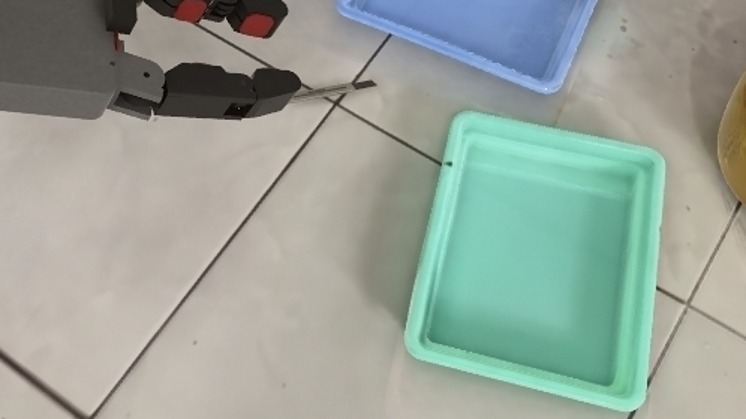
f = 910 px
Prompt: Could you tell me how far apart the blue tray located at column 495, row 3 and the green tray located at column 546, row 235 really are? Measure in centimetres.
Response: Approx. 29.2 cm

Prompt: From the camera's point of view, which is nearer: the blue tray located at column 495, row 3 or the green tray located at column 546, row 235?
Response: The green tray

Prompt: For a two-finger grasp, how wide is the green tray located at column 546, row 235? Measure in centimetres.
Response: Approx. 21.9 cm

